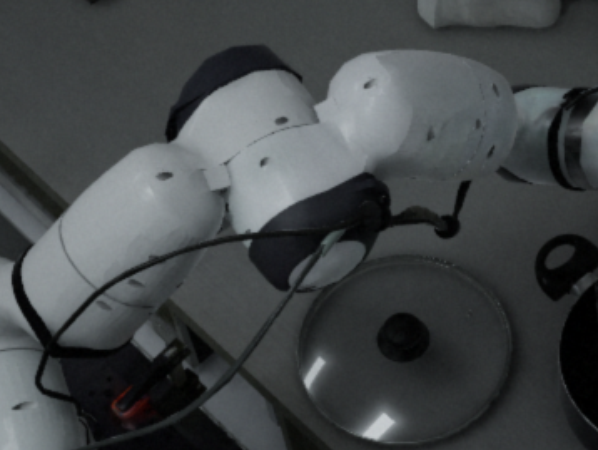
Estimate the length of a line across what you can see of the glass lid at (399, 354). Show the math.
Actual span ≈ 24.3 cm
Edge pixels: (317, 408), (492, 294)
Span in the image = √((492 - 317)² + (408 - 294)²) = 209 px
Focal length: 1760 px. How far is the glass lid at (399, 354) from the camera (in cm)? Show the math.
Distance = focal length · actual span / span in the image = 1760 · 24.3 / 209 = 204.6 cm
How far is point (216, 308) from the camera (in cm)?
206.5
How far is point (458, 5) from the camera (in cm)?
221.4
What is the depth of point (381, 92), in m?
1.414
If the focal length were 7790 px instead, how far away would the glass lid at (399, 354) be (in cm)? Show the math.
Distance = focal length · actual span / span in the image = 7790 · 24.3 / 209 = 905.7 cm
